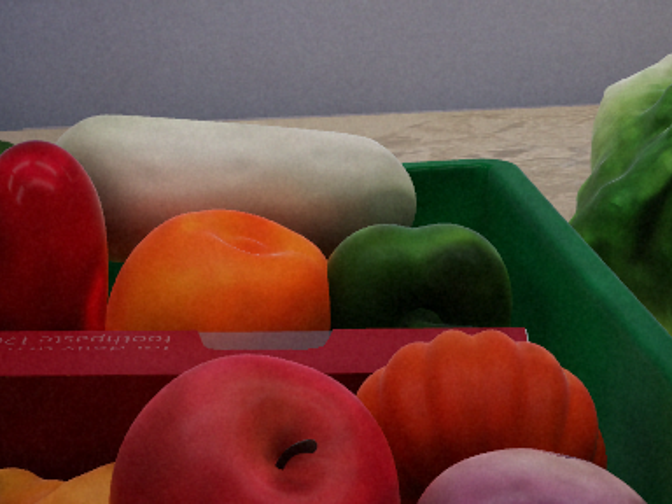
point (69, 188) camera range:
0.714 m.
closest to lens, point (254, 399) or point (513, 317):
Point (254, 399).
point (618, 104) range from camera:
0.865 m.
